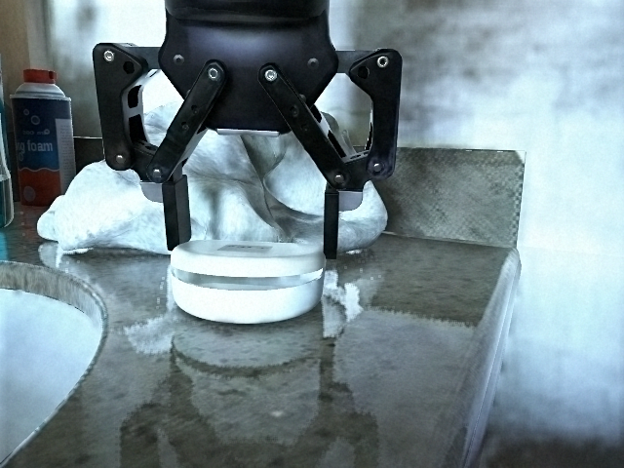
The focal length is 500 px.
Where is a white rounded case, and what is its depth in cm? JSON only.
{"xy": [230, 266], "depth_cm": 22.2}
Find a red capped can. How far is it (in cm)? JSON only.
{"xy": [37, 134], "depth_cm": 54.1}
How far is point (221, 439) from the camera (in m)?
0.146
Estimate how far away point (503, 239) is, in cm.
42.0
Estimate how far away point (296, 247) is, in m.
0.267
